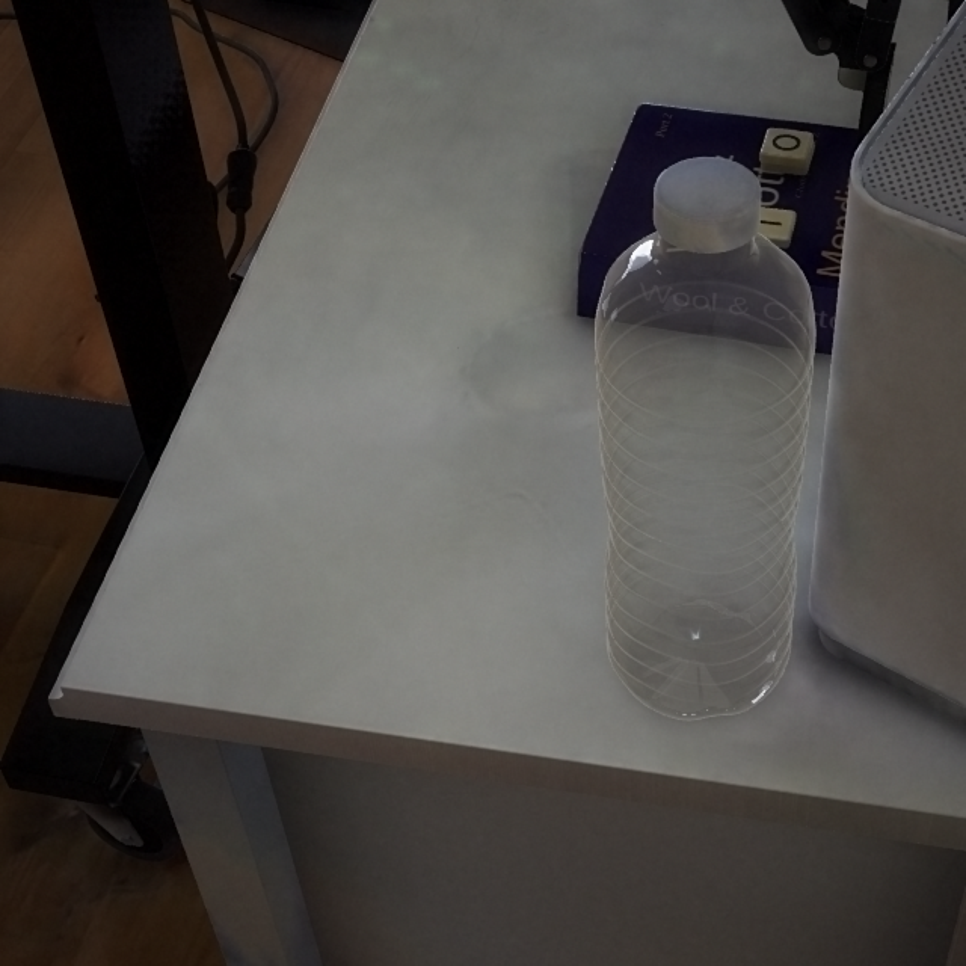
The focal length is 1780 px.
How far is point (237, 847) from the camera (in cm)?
69.8
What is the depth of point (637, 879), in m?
0.704
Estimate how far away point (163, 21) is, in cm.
114.0
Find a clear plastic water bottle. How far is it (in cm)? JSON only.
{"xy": [689, 350], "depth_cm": 46.5}
